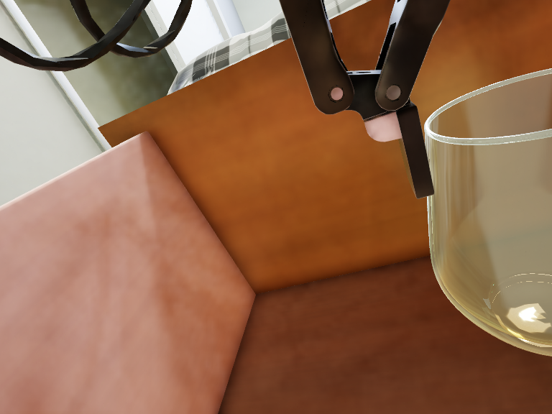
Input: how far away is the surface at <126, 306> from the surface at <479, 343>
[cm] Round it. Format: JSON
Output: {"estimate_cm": 19}
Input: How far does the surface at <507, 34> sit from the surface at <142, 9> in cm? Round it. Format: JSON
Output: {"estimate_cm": 18}
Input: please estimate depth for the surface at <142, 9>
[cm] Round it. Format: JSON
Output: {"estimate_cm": 15}
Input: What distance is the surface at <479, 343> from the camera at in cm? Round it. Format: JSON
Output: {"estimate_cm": 15}
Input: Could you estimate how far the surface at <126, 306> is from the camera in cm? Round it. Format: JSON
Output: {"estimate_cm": 16}
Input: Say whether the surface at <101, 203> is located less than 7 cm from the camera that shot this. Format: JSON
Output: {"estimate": false}
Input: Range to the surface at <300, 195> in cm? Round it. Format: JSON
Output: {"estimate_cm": 21}
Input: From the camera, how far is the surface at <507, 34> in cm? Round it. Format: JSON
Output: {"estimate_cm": 14}
